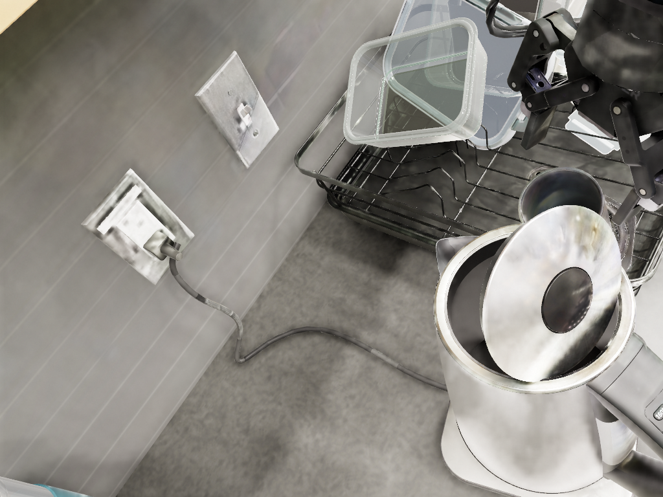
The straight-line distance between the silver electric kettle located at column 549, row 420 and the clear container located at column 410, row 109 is 43.7 cm.
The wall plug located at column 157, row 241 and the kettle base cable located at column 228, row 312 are 12.4 cm apart.
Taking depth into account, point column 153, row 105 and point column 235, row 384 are 33.8 cm apart.
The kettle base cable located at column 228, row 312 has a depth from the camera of 60.1 cm.
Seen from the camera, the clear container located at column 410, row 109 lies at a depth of 66.3 cm.
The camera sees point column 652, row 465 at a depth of 38.5 cm.
